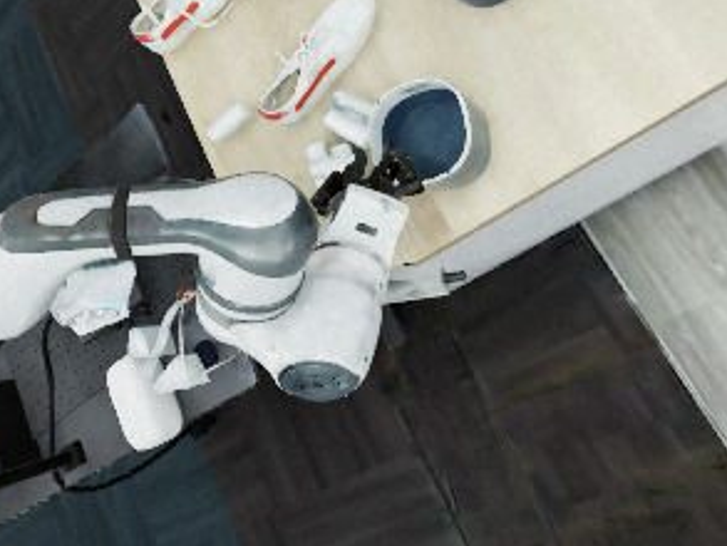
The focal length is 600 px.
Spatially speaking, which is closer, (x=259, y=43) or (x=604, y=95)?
(x=604, y=95)

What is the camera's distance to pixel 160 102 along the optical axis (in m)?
2.231

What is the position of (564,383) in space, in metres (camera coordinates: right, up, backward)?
(0.506, -0.278, -1.631)

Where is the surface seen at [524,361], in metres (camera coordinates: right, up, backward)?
(0.419, -0.229, -1.672)

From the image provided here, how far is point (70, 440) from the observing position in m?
1.254

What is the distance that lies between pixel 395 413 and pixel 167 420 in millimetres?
908

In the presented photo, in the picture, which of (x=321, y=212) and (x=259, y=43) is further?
(x=259, y=43)

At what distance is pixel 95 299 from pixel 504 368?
110.0 centimetres

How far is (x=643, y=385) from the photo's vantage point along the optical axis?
155.4 centimetres

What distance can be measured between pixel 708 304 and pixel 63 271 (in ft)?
4.781

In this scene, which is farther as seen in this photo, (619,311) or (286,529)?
(286,529)

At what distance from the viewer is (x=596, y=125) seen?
2.517ft

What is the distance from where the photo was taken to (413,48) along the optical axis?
2.841 ft

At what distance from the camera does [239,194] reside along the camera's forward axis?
18.54 inches

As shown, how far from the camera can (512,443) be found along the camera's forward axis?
1694 millimetres

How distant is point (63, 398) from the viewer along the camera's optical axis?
4.086 feet

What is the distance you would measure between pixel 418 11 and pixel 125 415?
83.9 centimetres
